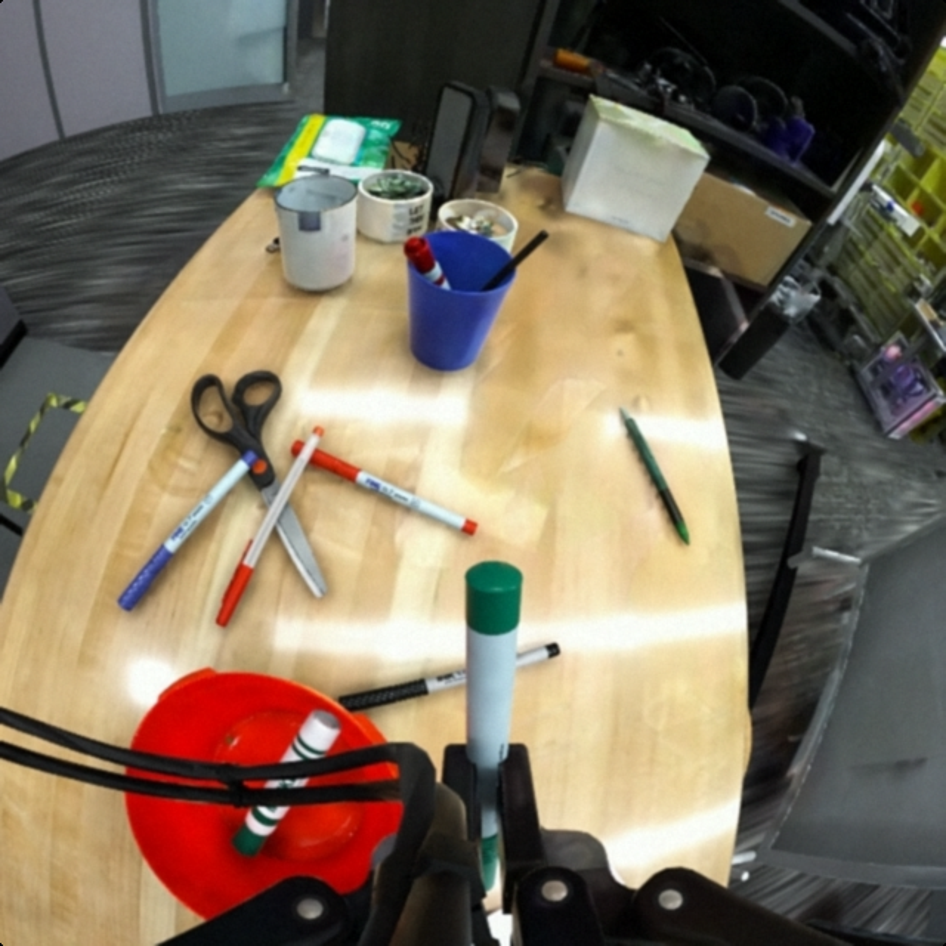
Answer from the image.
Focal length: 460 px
**Camera view: the scissors @ 257,419 left or right of the gripper?**
left

**Work out how far the scissors @ 257,419 is from the camera's viewpoint.**
31.1 cm

**I need the offset from my fingertips to the white mug @ 308,256 along my own left/right, up/down and forward/back axes.**
14.6 cm to the left / 21.5 cm up / 29.4 cm forward

